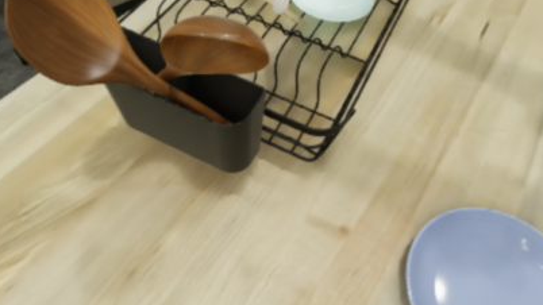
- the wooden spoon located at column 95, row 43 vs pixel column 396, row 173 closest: The wooden spoon located at column 95, row 43.
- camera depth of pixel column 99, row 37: 31.4 centimeters.
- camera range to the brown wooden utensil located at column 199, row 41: 29.3 centimeters.
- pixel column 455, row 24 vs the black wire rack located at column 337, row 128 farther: Pixel column 455, row 24.
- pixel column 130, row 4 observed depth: 180.0 centimeters.
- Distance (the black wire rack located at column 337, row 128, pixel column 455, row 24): 36.8 centimeters.
